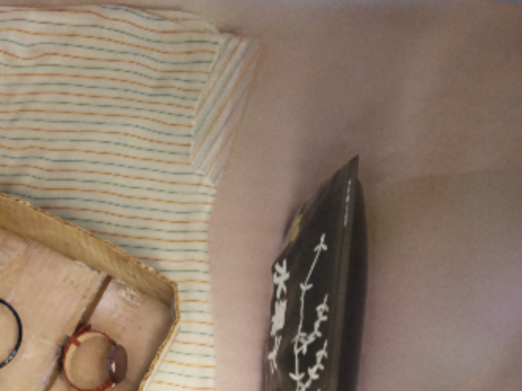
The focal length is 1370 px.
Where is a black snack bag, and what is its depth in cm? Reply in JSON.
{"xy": [297, 322], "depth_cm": 109.9}
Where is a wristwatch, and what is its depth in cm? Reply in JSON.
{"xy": [113, 376], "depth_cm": 114.4}
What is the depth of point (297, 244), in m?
1.130
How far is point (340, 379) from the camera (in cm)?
108.1
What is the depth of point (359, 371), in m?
1.125
